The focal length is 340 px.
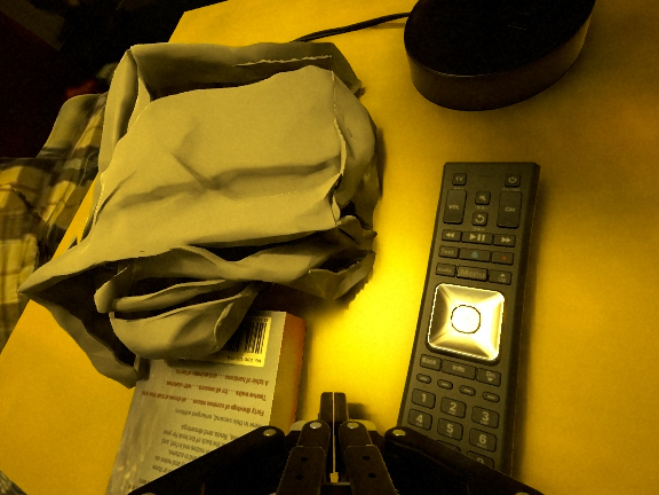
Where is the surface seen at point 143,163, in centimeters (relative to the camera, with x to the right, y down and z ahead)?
(-10.6, -4.8, 19.3)

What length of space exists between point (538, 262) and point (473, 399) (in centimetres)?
8.5

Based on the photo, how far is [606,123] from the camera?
20.2 centimetres

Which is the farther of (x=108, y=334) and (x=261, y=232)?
(x=108, y=334)

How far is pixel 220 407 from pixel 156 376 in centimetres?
5.8

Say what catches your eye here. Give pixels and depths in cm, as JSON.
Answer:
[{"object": "crumpled grey cloth", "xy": [228, 175], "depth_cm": 20.5}, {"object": "lamp power cord", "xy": [318, 34], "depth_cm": 33.6}, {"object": "black remote control", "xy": [485, 244], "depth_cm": 17.8}]

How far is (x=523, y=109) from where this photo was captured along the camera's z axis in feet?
0.742

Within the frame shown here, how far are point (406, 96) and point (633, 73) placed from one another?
14.0cm

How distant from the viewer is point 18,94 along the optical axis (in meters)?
1.414

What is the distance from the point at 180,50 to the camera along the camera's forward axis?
215 millimetres

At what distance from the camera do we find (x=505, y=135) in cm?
22.4

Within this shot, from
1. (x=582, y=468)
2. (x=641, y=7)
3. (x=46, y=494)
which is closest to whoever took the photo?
(x=582, y=468)

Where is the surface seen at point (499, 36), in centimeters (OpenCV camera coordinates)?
(10.9, -13.6, 21.9)

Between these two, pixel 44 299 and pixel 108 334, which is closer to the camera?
pixel 44 299

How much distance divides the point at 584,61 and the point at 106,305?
1.059ft

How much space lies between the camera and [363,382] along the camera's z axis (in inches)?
7.85

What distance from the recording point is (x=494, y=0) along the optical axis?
0.717 feet

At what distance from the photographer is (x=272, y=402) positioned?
0.186m
